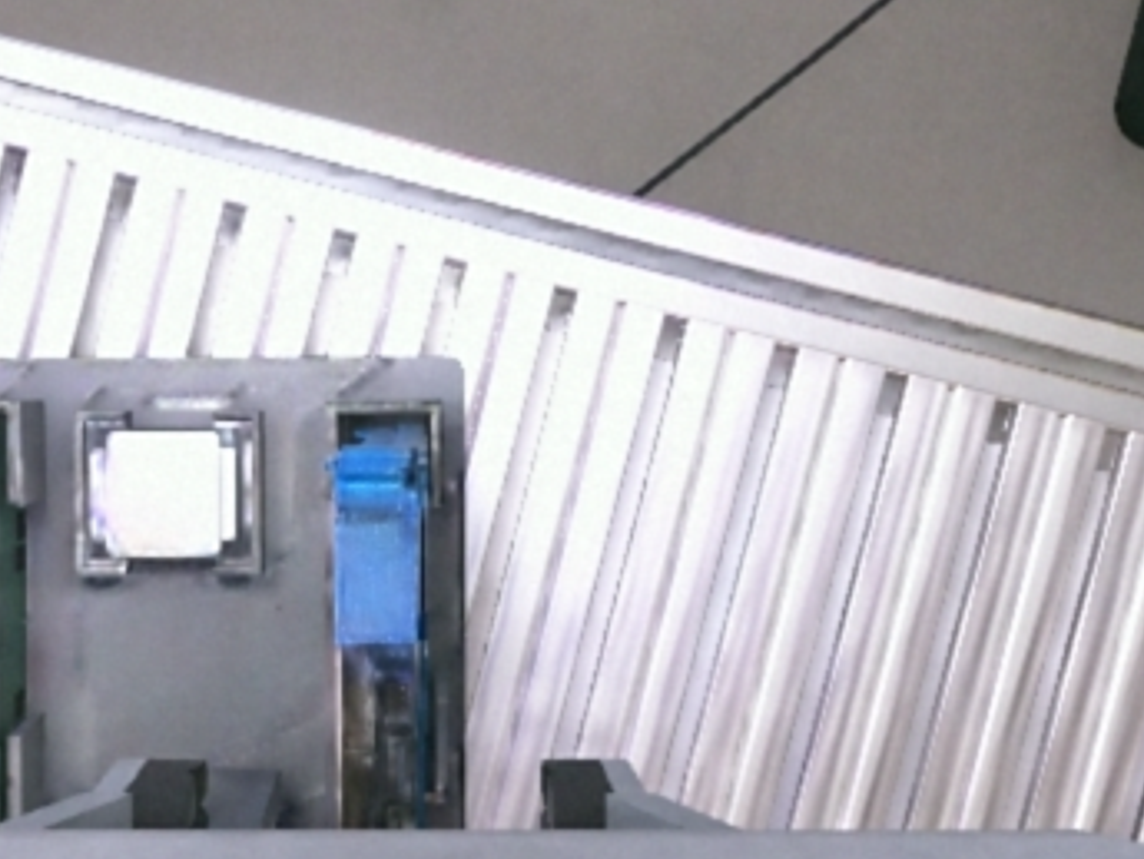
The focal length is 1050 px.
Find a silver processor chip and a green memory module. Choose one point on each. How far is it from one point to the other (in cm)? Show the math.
Silver processor chip: at (137, 502), depth ≈ 35.4 cm
Green memory module: at (14, 595), depth ≈ 35.6 cm
Offset in the image plane ≈ 5.3 cm
Depth offset = 35.6 − 35.4 = 0.2 cm
Total distance = √(offset in the image plane² + depth offset²) = √(5.3² + 0.2²) = 5.3 cm
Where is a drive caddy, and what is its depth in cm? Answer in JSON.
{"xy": [363, 645], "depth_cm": 22.2}
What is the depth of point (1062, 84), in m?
1.19
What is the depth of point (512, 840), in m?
0.12
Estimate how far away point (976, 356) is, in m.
0.37
